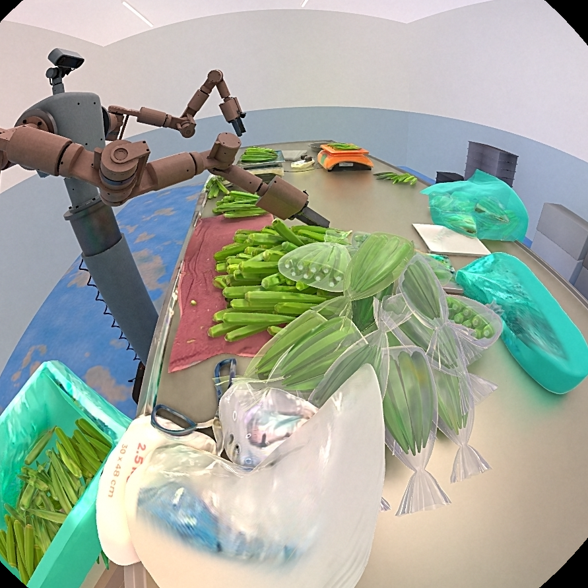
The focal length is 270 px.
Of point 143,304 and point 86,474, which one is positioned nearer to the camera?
point 86,474

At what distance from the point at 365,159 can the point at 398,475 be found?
1.48m

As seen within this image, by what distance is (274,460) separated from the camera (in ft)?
0.76

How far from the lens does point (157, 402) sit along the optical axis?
36.8 centimetres

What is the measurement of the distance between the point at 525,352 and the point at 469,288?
0.20 metres

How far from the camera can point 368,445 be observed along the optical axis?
211mm

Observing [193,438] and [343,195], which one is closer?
[193,438]

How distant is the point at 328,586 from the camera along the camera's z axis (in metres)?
0.12

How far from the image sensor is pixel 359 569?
0.427ft

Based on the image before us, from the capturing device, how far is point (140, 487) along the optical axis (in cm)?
21.1

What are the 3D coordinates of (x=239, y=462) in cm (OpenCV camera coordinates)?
(-6.3, 19.8, 27.0)

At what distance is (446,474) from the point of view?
0.26 m

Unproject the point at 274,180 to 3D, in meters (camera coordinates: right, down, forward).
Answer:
(-0.045, -0.268, 0.597)

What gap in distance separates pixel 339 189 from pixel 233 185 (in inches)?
20.78

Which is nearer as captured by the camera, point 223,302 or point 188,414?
point 188,414

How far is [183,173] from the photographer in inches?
19.66

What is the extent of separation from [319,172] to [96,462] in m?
1.51

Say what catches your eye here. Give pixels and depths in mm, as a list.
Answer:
- milky plastic bag (326, 480): 200 mm
- teal bag (488, 279): 483 mm
- okra packet (423, 280): 320 mm
